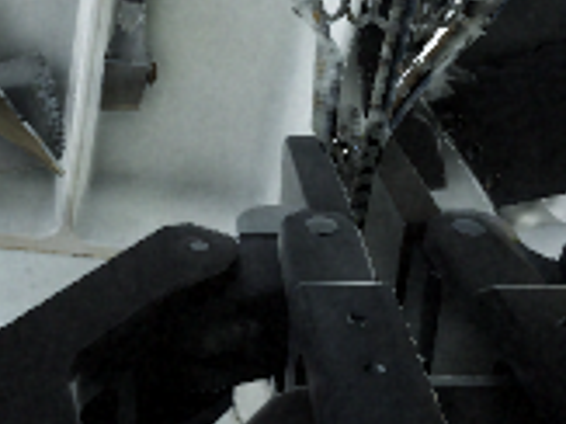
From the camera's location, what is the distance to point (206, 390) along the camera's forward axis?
12.8 cm

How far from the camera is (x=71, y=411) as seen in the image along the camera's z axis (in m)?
0.087

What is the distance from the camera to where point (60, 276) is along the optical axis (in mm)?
272

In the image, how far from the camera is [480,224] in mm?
132

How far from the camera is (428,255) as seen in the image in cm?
13.0

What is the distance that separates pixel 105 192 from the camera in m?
0.395

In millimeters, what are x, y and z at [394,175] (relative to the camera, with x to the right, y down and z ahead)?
(19, -7, 153)

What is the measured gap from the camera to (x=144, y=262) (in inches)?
4.50

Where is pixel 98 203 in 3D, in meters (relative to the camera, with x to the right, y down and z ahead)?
(-0.087, -0.004, 0.387)

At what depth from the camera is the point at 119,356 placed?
4.03 inches

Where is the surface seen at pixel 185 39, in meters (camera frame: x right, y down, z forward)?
(-0.044, -0.077, 0.369)

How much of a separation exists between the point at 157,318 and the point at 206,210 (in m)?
0.296

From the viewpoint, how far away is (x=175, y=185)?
0.406m
